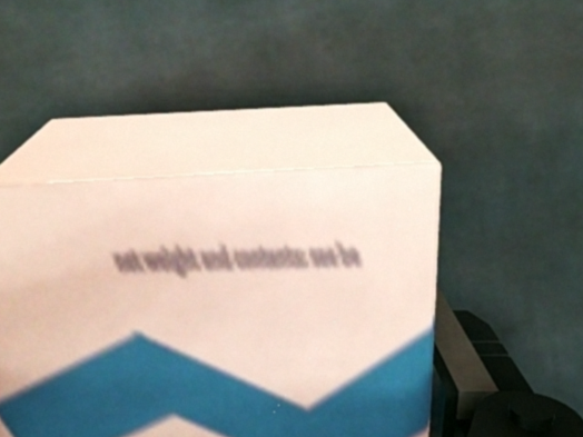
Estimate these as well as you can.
* **sensor-to-spot at pixel (12,387) distance:** 10.0 cm
* **the spot at pixel (446,212) observed depth:** 14.7 cm
* **the spot at pixel (374,178) distance from viewpoint:** 9.3 cm
* **the spot at pixel (527,42) camera distance:** 13.7 cm
